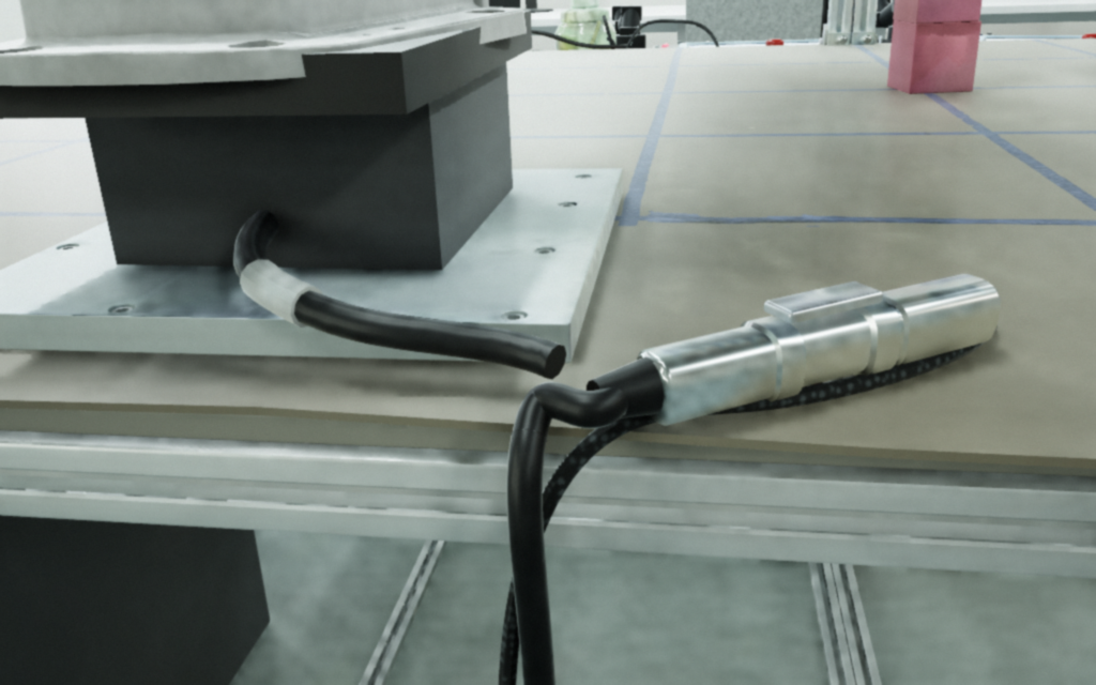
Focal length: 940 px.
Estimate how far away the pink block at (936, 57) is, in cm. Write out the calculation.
True size ≈ 8.0 cm
Edges: (889, 57), (976, 58)
Size in the image = √((976 - 889)² + (58 - 57)²) = 87 px
Depth = focal length × true size / size in the image = 940 × 8.0 / 87 = 86.4 cm
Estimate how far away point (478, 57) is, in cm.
35.5
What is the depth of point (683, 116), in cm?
80.2
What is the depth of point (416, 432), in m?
0.299
